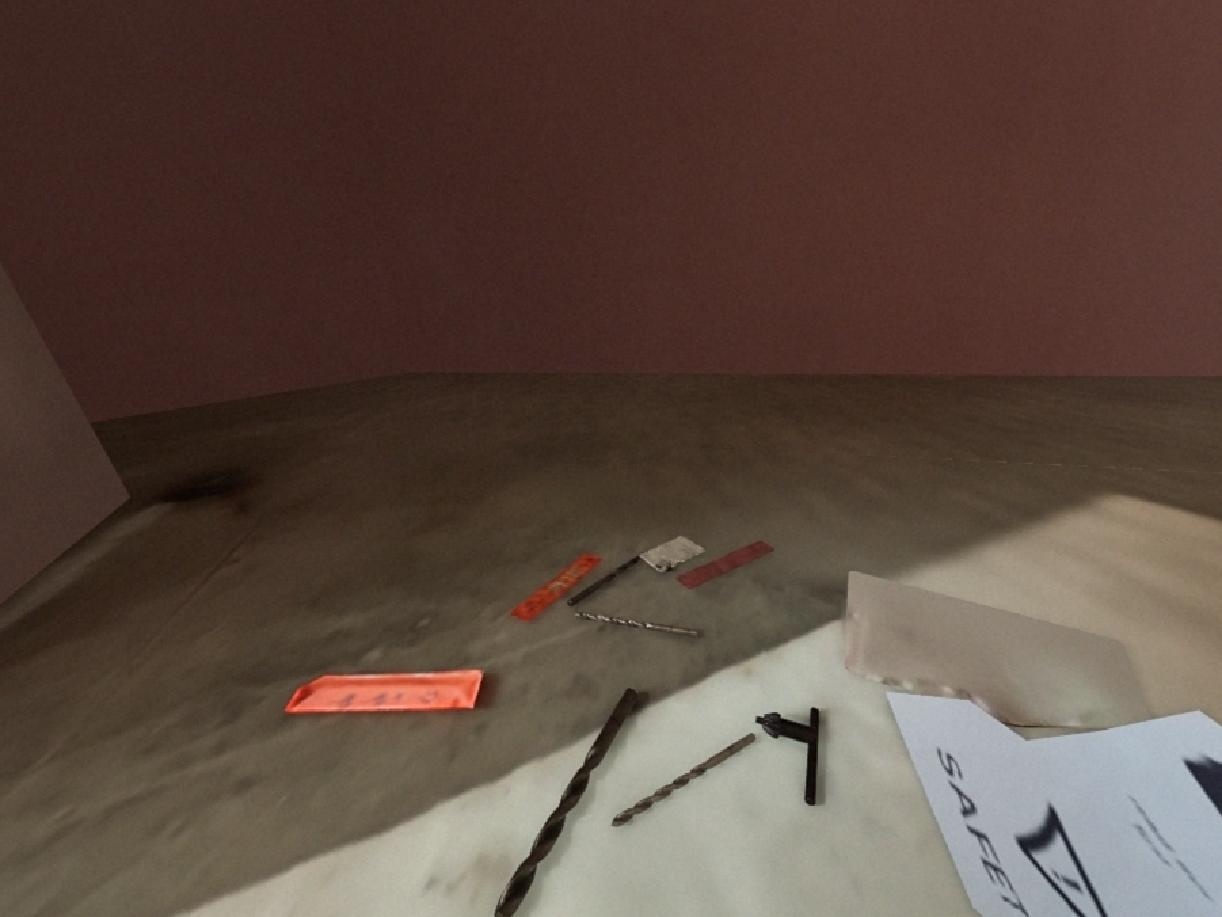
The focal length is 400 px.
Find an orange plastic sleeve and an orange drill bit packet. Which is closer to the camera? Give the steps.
Orange plastic sleeve: at (406, 697), depth ≈ 26.8 cm
Orange drill bit packet: at (528, 611), depth ≈ 35.0 cm
Comparison: 26.8 < 35.0
Answer: orange plastic sleeve
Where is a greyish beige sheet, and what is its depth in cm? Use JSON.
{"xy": [1058, 672], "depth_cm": 27.7}
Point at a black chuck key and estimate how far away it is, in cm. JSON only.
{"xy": [795, 733], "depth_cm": 23.5}
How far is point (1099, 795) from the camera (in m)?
0.20
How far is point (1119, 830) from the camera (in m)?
0.19
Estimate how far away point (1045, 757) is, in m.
0.22
